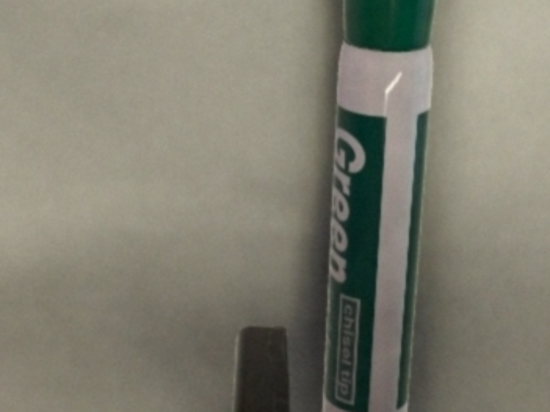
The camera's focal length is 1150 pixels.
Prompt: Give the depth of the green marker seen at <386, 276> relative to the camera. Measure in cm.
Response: 22.4cm

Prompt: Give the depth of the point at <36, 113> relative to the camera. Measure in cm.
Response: 22.9cm

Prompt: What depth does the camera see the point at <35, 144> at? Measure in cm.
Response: 23.2cm

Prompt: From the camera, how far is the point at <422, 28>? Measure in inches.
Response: 8.2in

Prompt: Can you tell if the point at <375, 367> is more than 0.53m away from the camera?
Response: No

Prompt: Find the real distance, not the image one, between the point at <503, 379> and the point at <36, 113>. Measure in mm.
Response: 117mm

